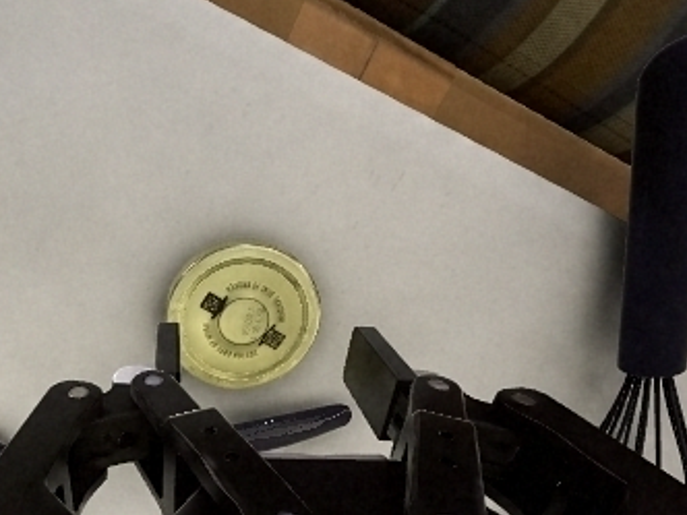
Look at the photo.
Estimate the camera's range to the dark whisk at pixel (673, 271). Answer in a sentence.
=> Looking through the camera, the dark whisk at pixel (673, 271) is about 237 mm away.
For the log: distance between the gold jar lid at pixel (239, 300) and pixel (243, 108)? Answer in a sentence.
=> The real-world distance between the gold jar lid at pixel (239, 300) and pixel (243, 108) is approximately 70 mm.
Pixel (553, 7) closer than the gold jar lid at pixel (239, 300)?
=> no
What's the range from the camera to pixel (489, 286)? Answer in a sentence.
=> The distance from the camera to pixel (489, 286) is 243 mm.
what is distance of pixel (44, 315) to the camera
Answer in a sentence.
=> Measured from the camera, pixel (44, 315) is 179 mm away.
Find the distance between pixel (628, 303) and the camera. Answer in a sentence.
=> Measured from the camera, pixel (628, 303) is 248 mm away.
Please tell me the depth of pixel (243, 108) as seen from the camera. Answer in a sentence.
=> The estimated depth of pixel (243, 108) from the camera is 189 mm.
